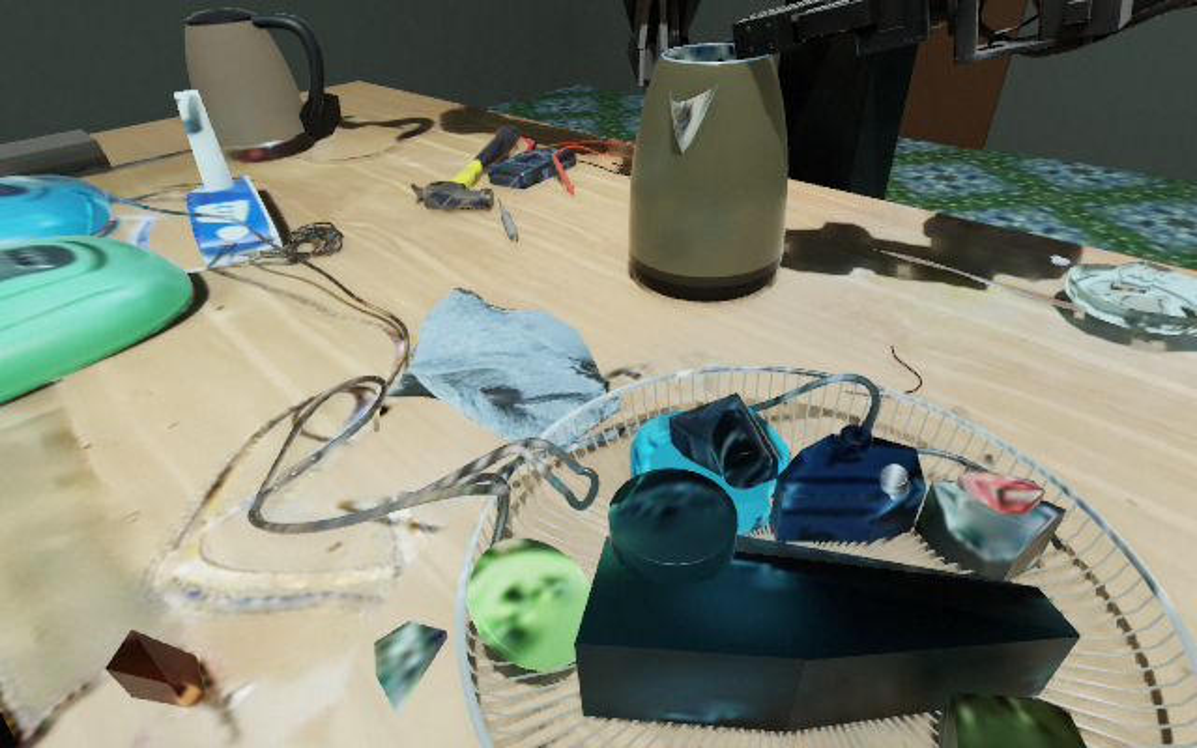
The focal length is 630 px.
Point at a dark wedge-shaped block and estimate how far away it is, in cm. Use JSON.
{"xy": [835, 616], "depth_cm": 26.0}
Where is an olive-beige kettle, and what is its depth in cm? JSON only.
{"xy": [707, 217], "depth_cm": 53.5}
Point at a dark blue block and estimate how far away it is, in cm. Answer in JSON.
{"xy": [866, 498], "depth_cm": 33.2}
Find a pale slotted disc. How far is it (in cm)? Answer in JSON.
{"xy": [1160, 296], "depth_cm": 52.8}
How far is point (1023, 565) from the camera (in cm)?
32.5
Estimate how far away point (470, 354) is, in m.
0.527
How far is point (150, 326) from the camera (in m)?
0.588
